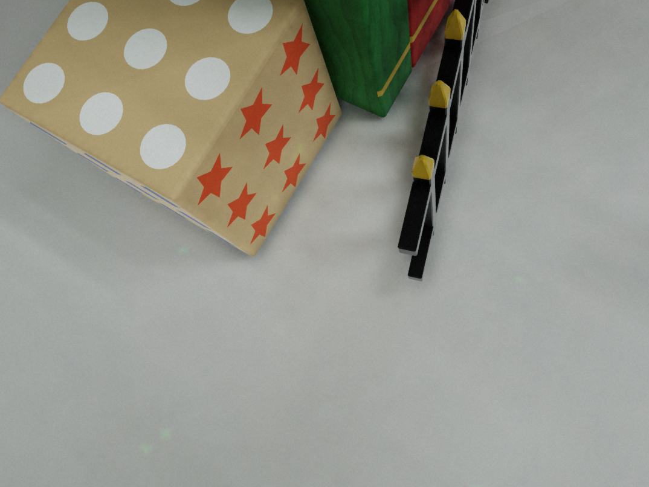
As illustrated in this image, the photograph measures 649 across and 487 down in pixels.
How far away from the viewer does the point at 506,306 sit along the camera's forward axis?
6.03 inches

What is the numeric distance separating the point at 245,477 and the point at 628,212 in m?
0.136

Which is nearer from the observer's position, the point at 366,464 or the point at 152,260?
the point at 366,464

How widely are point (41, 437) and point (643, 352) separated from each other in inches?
7.13

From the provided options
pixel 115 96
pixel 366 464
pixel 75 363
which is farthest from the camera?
pixel 75 363

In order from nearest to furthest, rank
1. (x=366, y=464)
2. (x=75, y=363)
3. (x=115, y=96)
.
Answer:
1. (x=115, y=96)
2. (x=366, y=464)
3. (x=75, y=363)

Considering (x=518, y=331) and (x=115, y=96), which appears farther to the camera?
(x=518, y=331)

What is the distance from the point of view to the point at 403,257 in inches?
6.41

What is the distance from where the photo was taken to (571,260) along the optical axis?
15.3cm

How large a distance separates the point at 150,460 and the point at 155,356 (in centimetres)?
3.1

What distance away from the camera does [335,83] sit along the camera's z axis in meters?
0.169

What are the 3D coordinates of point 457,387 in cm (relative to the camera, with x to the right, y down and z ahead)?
(3.8, 4.1, 15.0)

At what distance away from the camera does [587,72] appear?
0.166 meters

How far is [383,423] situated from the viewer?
152 millimetres

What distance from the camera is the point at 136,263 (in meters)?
0.180

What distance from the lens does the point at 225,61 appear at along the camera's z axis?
0.124 metres

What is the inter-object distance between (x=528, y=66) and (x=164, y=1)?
0.365ft

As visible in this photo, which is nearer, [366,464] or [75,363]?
[366,464]

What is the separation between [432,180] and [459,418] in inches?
2.84

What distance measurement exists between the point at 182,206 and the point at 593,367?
0.384ft

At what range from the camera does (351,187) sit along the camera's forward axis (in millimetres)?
172

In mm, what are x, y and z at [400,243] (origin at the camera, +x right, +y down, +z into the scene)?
(16, 0, 113)

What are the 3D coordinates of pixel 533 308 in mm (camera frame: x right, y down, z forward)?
(60, 19, 151)
